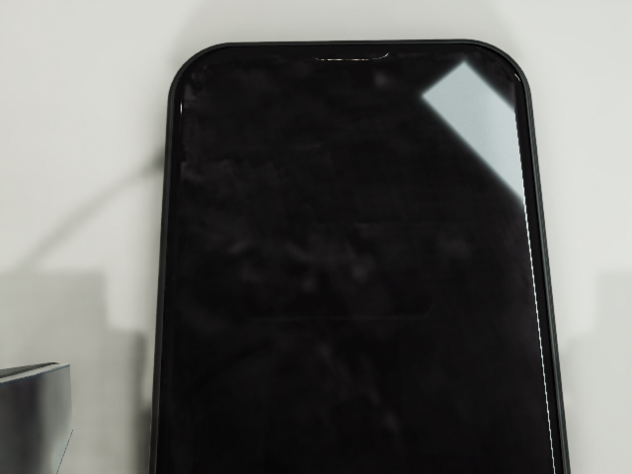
How far is the surface at (170, 300) from me, looking through this camera in millimeters?
141 millimeters

Which is more close to camera, the surface at (103, 5) or the surface at (278, 464)?
the surface at (278, 464)

Find the distance between the surface at (381, 6) and the camera. Answer in millimeters.
174 millimeters

